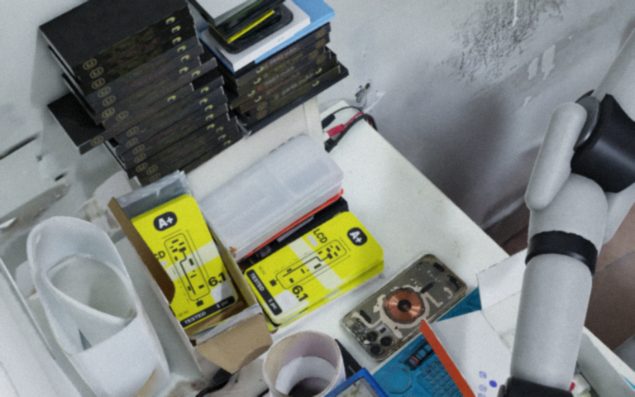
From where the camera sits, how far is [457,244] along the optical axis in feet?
4.041

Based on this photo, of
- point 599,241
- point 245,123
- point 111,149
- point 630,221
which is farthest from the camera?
point 630,221

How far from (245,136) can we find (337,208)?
164 millimetres

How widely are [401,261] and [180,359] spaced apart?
12.60 inches

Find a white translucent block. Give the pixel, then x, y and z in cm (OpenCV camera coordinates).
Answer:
(274, 179), at (-5.8, -2.6, 121.2)

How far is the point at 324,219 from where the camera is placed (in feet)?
4.047

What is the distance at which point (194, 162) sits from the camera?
1.140 metres

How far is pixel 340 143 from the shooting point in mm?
1357

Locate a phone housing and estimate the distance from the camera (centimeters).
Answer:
(411, 291), 118.9 centimeters

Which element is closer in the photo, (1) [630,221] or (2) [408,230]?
(2) [408,230]

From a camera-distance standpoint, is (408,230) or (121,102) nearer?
(121,102)

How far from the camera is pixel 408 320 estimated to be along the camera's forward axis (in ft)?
3.820

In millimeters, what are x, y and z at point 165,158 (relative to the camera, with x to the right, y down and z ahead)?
(-185, -49, 1104)

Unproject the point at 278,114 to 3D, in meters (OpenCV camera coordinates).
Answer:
(-0.051, -0.109, 1.175)

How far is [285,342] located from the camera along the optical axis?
3.372 feet

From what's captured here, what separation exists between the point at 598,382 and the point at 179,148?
22.56 inches

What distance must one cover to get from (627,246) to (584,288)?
4.559ft

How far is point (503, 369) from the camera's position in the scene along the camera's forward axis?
1.002 meters

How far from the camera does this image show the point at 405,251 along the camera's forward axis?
123.3 cm
